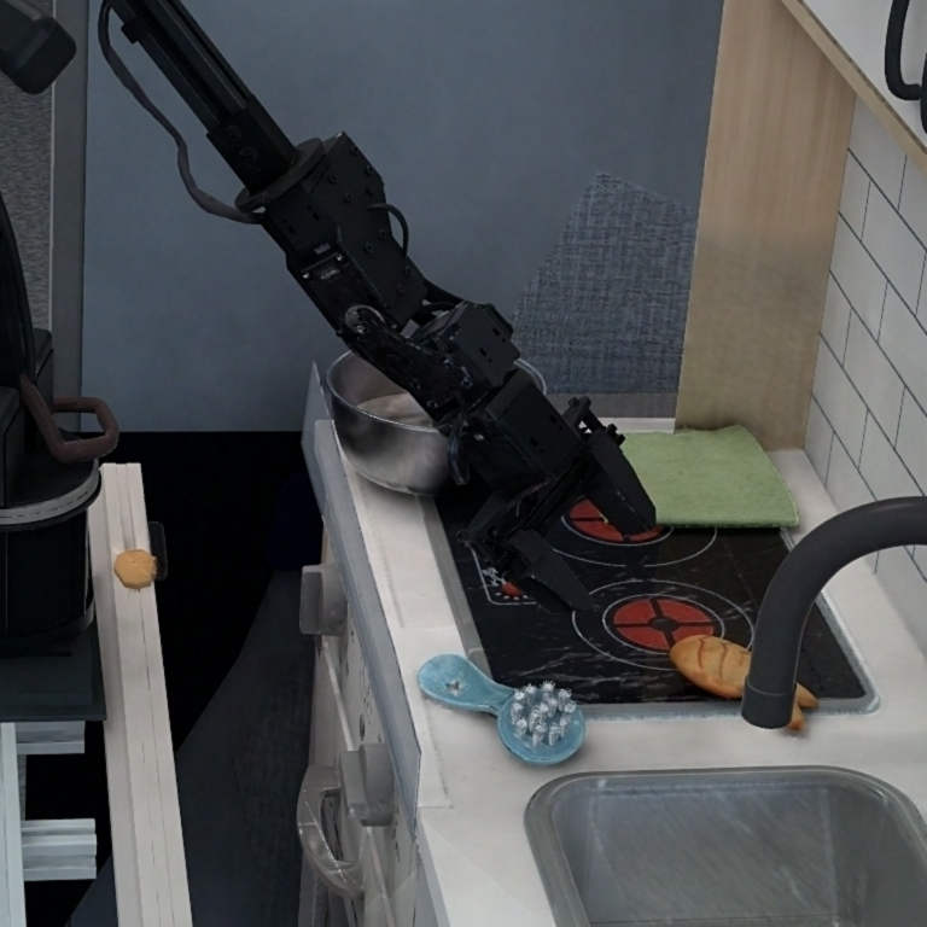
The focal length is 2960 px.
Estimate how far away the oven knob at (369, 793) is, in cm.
144.5
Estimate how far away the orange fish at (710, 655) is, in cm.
148.0
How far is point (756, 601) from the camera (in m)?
1.522
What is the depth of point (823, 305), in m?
1.654
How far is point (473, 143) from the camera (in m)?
1.710
